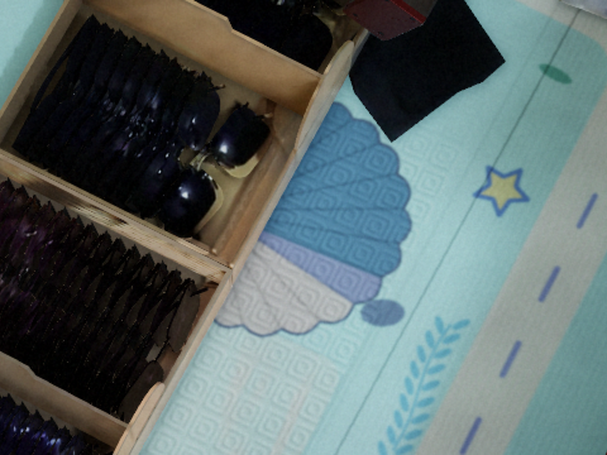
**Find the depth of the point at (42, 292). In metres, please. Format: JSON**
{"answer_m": 2.3}

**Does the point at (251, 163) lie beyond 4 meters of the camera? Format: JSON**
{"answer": false}

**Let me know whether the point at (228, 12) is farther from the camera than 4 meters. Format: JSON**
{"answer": false}

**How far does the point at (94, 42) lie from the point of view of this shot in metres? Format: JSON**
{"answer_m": 2.4}

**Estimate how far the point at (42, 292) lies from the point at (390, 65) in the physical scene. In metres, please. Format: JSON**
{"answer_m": 0.4}

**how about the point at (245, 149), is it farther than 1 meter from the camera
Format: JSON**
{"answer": true}

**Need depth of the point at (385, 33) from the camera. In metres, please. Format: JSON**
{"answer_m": 2.3}

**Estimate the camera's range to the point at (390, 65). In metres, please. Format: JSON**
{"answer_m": 2.4}

